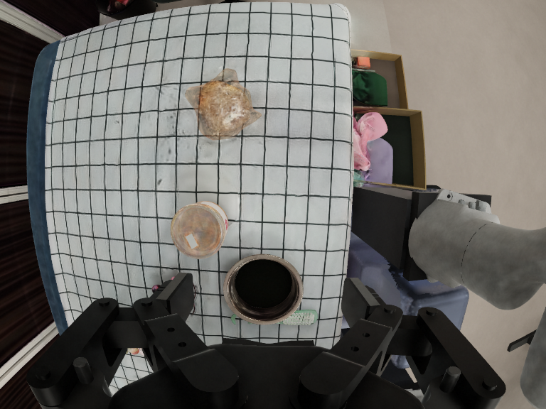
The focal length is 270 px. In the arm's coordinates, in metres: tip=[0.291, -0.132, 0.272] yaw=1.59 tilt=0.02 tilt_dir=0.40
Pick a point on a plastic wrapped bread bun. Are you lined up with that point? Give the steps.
Plastic wrapped bread bun: pixel (232, 108)
Where the gripper would land: (268, 209)
Error right in the picture ~ -0.060 m
Error up in the picture ~ 0.160 m
Picture right, in the arm's axes = (cos(yaw), sin(yaw)) = (cos(1.59), sin(1.59)) = (-0.019, 1.000)
Picture up, in the arm's axes = (-sin(yaw), cos(yaw)) = (-1.000, -0.019)
Move = error right * picture right + error up * picture up = -0.060 * (-0.019, 1.000) + 0.160 * (-1.000, -0.019) = (-0.159, -0.063) m
Target = tip + move = (0.291, -0.132) + (-0.159, -0.063) = (0.132, -0.195) m
Distance to move = sqrt((-0.159)**2 + (-0.063)**2) = 0.171 m
Lined up (within 0.02 m)? 0.171 >= 0.02, so no
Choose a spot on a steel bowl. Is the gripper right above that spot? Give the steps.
Steel bowl: pixel (272, 277)
Where the gripper would land: (268, 209)
Error right in the picture ~ 0.012 m
Error up in the picture ~ -0.120 m
Picture right, in the arm's axes = (cos(yaw), sin(yaw)) = (cos(1.59), sin(1.59)) = (-0.019, 1.000)
Picture up, in the arm's axes = (-sin(yaw), cos(yaw)) = (-1.000, -0.019)
Move = error right * picture right + error up * picture up = 0.012 * (-0.019, 1.000) + (-0.120) * (-1.000, -0.019) = (0.120, 0.014) m
Target = tip + move = (0.291, -0.132) + (0.120, 0.014) = (0.411, -0.118) m
Distance to move = sqrt(0.120**2 + 0.014**2) = 0.121 m
Lined up (within 0.02 m)? 0.121 >= 0.02, so no
